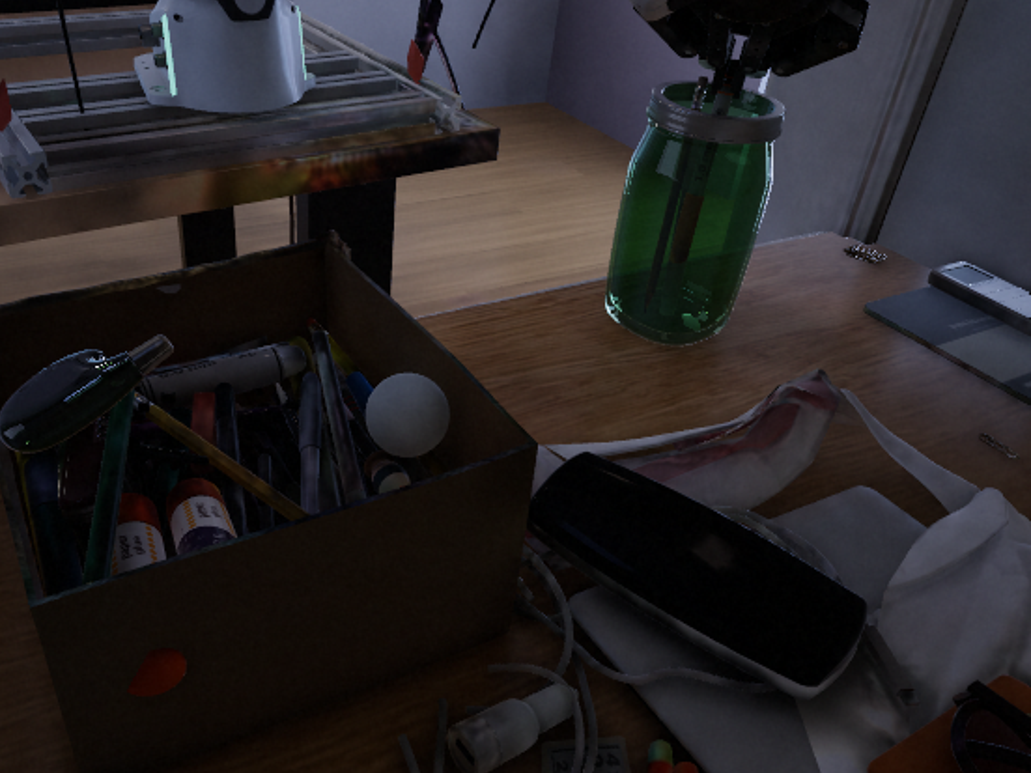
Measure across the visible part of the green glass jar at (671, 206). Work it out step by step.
True span ≈ 9.7 cm
Endpoints: (622, 193), (758, 231)
Apparent span = √((758 - 622)² + (231 - 193)²) = 141 px
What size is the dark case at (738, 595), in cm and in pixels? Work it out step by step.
True span ≈ 16.5 cm
Endpoints: (542, 483), (851, 660)
Apparent span = √((851 - 542)² + (660 - 483)²) = 356 px
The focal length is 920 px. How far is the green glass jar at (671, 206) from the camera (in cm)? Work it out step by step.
Depth = focal length × true span / apparent span = 920 × 9.7 / 141 = 63.3 cm
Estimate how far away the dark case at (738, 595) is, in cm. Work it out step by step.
Depth = focal length × true span / apparent span = 920 × 16.5 / 356 = 42.6 cm
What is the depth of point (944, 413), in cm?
63.2
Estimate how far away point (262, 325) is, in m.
0.545
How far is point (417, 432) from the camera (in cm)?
42.1
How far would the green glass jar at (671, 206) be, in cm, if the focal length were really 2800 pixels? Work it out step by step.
Depth = focal length × true span / apparent span = 2800 × 9.7 / 141 = 192.6 cm
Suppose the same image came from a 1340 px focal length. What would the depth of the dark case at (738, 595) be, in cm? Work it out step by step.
Depth = focal length × true span / apparent span = 1340 × 16.5 / 356 = 62.1 cm
